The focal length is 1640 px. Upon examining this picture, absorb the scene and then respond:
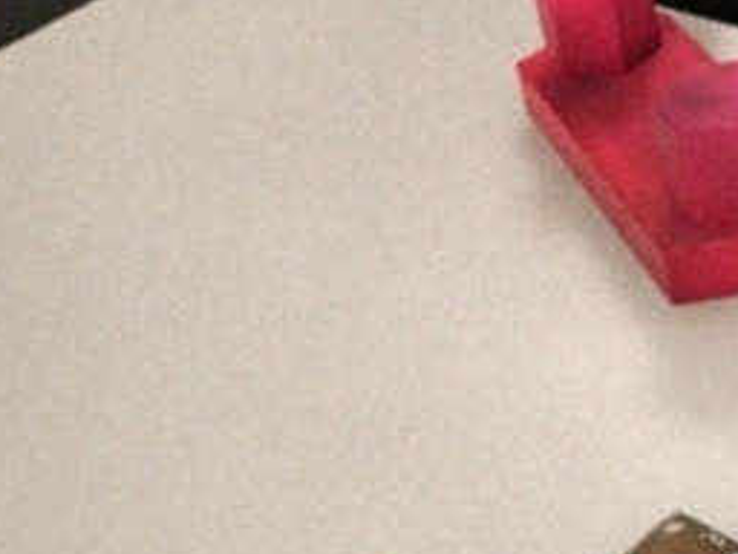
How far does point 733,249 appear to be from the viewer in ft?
1.414

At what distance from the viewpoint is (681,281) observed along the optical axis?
0.438 metres

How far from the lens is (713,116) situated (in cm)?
41.9

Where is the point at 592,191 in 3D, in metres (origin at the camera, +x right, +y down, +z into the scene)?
(0.068, -0.026, 0.492)

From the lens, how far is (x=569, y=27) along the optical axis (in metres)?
0.509

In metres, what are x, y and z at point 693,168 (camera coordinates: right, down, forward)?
(0.085, -0.028, 0.424)

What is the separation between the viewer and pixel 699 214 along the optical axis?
43.3 cm

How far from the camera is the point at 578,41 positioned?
511 millimetres

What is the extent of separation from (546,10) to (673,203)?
97mm

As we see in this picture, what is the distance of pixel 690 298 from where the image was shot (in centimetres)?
44.1

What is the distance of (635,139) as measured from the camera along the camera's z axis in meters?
0.482
